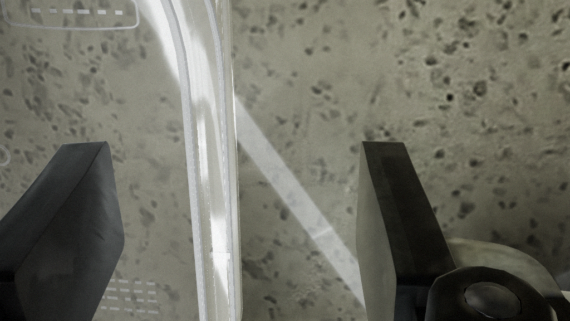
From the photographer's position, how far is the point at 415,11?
15.2 centimetres

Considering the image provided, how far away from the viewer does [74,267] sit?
0.252ft

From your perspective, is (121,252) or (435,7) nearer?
(121,252)

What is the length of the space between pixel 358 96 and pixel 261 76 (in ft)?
0.096

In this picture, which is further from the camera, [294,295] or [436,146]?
[294,295]

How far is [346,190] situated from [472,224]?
0.041m

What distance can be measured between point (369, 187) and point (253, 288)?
126 millimetres

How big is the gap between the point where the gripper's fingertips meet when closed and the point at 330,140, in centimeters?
7.5

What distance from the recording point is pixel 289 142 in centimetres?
17.3

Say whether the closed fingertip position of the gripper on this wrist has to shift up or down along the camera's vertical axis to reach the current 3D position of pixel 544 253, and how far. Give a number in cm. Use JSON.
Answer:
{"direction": "down", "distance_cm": 2.5}

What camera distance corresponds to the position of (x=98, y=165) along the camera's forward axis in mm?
87

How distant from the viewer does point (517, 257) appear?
68 mm

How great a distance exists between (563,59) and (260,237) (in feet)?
0.351

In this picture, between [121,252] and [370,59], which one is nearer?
[121,252]

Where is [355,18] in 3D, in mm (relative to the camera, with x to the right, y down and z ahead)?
(20, -39, 155)

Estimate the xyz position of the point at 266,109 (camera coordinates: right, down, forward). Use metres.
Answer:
(-0.006, -0.016, 0.170)

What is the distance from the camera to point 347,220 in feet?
0.599

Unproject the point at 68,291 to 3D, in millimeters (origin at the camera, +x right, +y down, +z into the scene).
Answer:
(-29, 18, 75)

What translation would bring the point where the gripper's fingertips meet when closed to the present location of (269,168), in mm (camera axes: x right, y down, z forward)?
(4, -2, 78)

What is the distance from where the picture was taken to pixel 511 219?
175 mm

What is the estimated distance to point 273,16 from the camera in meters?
0.158

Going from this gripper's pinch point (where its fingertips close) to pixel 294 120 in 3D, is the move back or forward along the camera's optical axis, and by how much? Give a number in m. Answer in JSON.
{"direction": "forward", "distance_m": 0.070}

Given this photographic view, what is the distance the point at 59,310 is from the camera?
73mm

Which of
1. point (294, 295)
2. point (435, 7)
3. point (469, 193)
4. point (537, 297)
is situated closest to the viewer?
point (537, 297)

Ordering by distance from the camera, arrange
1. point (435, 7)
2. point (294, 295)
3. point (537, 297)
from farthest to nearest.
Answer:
1. point (294, 295)
2. point (435, 7)
3. point (537, 297)

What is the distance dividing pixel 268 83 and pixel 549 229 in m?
0.099
